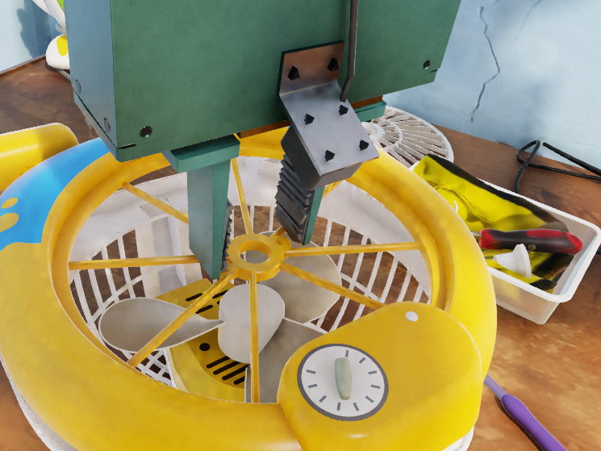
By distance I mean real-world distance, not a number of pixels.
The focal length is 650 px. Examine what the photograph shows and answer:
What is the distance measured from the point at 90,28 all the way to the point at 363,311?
328 millimetres

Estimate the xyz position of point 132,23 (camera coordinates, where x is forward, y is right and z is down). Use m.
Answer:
(0.185, -0.049, -0.059)

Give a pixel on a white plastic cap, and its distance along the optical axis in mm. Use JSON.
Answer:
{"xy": [516, 262], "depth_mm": 487}

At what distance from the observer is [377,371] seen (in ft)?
0.817

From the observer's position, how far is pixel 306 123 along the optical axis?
233 millimetres

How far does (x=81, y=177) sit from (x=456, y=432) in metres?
0.214

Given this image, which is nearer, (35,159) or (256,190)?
(35,159)

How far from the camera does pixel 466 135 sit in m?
0.724

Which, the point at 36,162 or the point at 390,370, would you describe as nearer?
the point at 390,370

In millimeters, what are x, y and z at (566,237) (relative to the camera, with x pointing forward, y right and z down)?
(520, 212, 9)

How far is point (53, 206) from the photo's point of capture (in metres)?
0.308

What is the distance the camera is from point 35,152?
0.350 metres

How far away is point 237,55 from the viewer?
0.706ft

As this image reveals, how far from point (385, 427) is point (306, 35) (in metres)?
0.142

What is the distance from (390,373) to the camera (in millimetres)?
250

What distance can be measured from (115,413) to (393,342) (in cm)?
10.9

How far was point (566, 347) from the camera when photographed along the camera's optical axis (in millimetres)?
470
